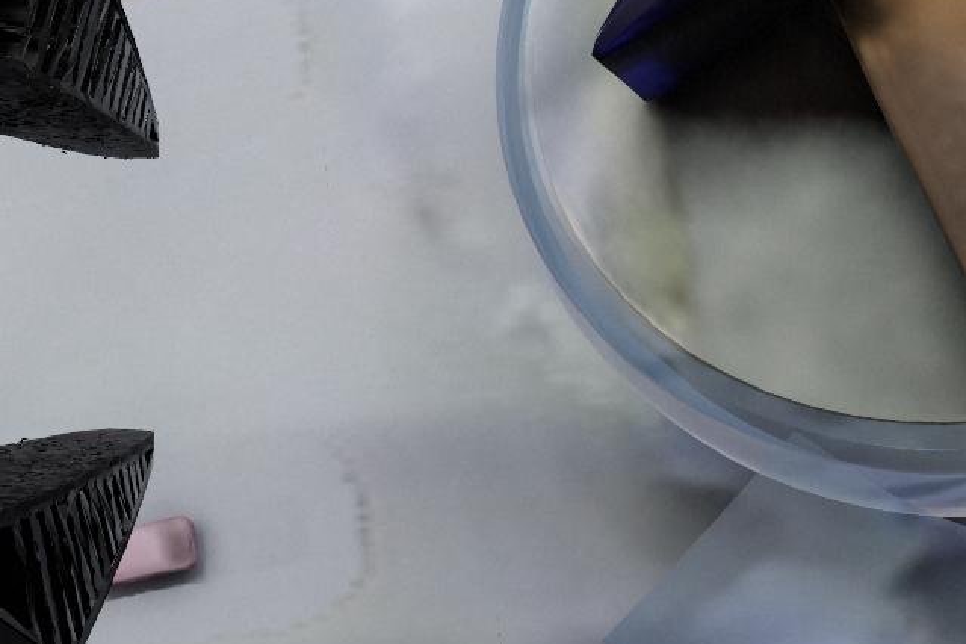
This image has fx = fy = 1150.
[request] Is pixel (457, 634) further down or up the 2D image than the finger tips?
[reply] Down
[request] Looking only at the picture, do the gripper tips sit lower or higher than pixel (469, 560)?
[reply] Higher
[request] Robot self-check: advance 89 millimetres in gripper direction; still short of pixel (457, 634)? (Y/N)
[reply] N
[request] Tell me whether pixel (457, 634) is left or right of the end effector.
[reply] Right
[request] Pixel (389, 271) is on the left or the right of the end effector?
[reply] Right
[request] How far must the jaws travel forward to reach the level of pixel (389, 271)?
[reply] 5.4 centimetres
